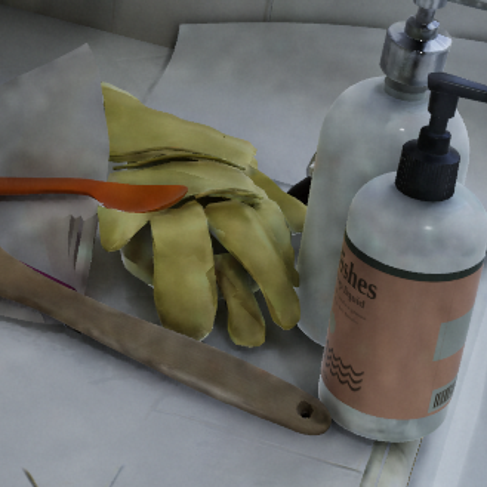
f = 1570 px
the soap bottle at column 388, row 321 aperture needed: 0.066 m
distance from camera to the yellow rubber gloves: 0.818 m
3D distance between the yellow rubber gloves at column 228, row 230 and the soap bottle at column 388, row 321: 0.125 m
